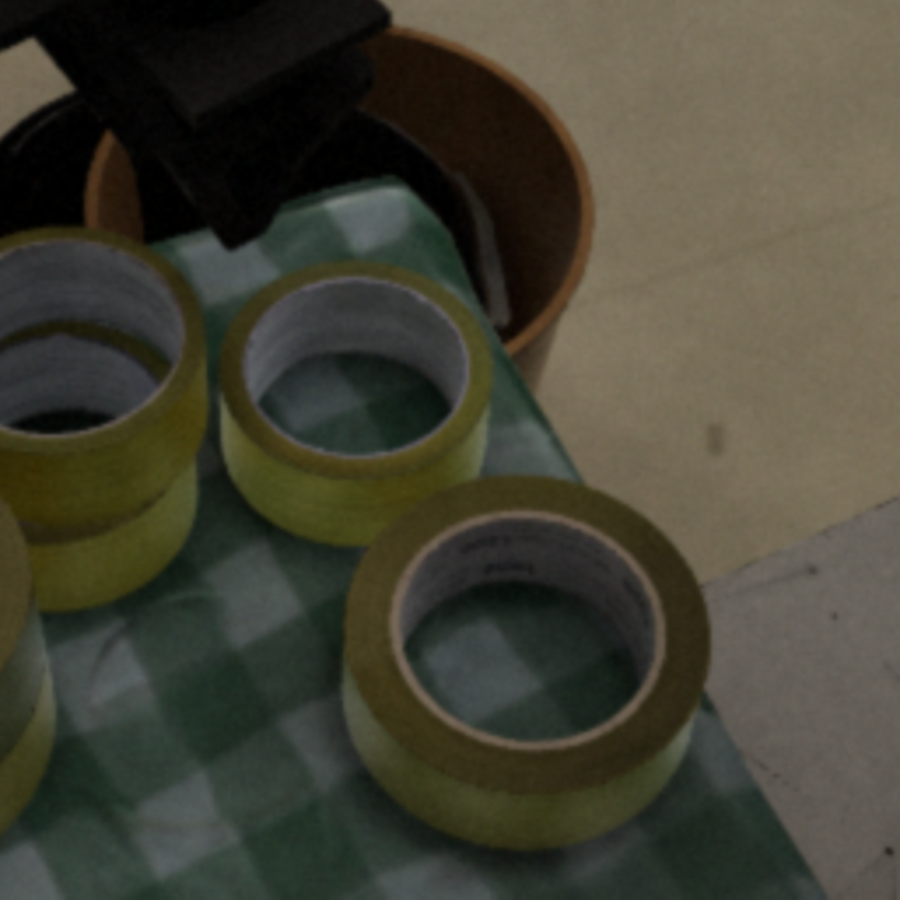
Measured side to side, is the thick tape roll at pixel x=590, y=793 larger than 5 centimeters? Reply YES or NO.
YES
